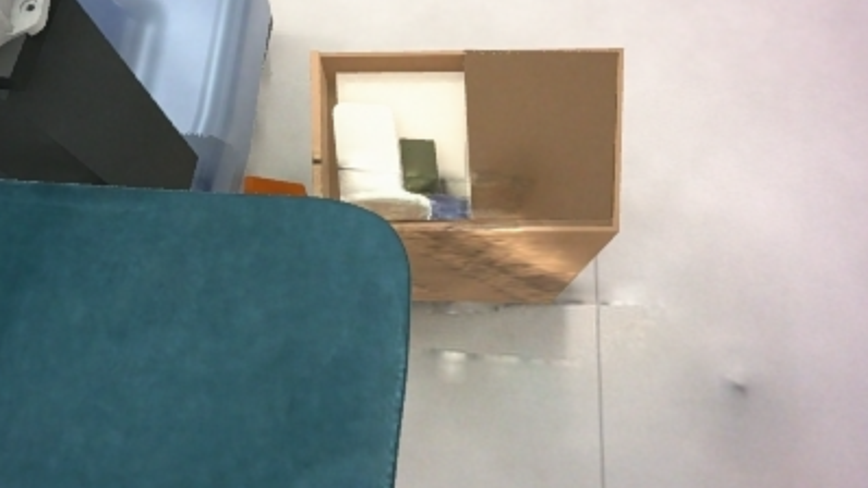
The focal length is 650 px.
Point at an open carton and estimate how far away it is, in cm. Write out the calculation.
Location: (491, 227)
Edge pixels: (311, 175), (621, 175)
Apparent span = 621 - 311 = 310 px
Actual span ≈ 38.9 cm
Distance from the camera = focal length · actual span / apparent span = 650 · 38.9 / 310 = 81.6 cm
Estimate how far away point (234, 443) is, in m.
0.45
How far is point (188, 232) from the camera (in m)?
0.52
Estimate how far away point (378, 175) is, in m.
0.86
